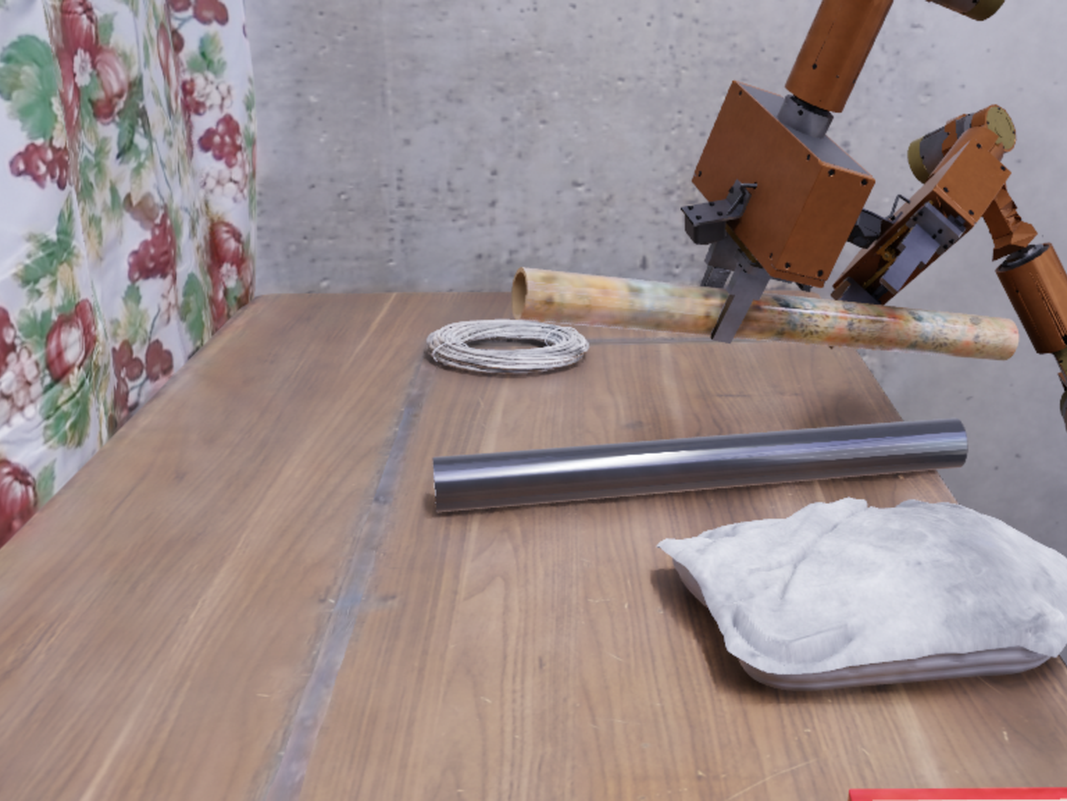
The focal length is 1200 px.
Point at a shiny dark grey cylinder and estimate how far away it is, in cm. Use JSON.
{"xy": [589, 462], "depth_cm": 96.1}
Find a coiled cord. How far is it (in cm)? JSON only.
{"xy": [468, 358], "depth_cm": 126.9}
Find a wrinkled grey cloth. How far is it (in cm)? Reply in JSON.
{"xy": [771, 608], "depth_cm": 74.7}
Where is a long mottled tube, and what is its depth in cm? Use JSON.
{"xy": [878, 320], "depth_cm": 93.7}
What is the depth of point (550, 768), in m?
0.66
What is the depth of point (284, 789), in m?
0.64
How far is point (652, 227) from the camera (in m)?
1.58
